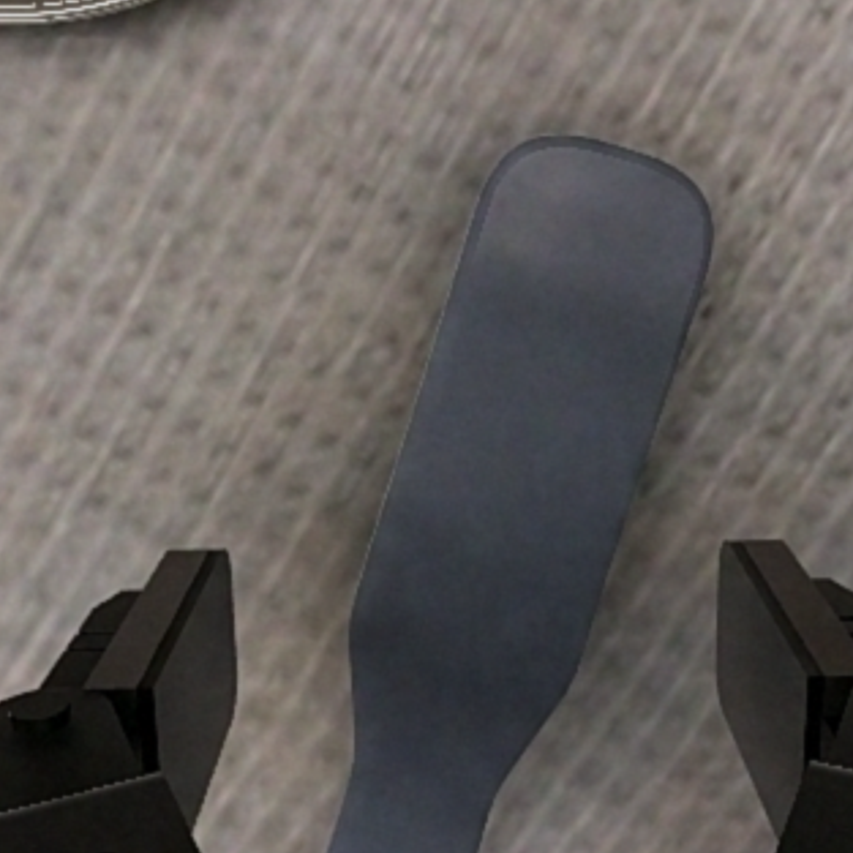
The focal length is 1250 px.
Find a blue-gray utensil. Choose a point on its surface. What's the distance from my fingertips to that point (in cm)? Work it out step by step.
Where the fingertips would meet: at (476, 624), depth ≈ 15.2 cm
Blue-gray utensil: at (532, 540), depth ≈ 20.5 cm
Forward = object depth - fingertip depth = 20.5 - 15.2 = 5.3 cm
Right of the fingertips ≈ 1.0 cm
Down from the fingertips ≈ -0.2 cm
Total distance = sqrt(forward^2 + right^2 + down^2) = sqrt(5.3^2 + 1.0^2 + (-0.2)^2) = 5.4 cm
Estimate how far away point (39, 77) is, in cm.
21.8
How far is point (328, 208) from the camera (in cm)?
22.4
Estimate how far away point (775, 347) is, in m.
0.23
